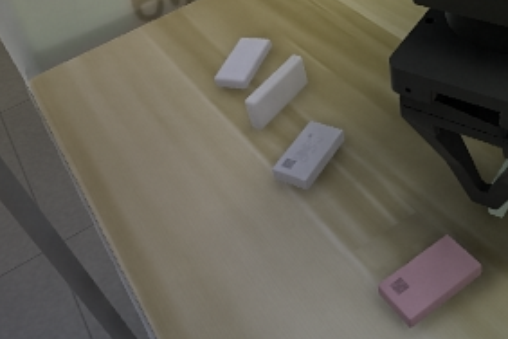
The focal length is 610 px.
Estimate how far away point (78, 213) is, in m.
1.39
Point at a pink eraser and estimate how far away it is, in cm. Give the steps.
Pixel: (449, 258)
Edge pixels: (392, 308), (466, 251)
Size in the image = √((466 - 392)² + (308 - 251)²) = 93 px
Real size ≈ 4.5 cm
Distance = focal length × real size / size in the image = 610 × 4.5 / 93 = 29.5 cm
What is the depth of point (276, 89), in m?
0.38
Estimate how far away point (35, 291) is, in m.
1.25
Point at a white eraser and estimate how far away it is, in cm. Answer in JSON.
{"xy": [235, 69], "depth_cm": 42.2}
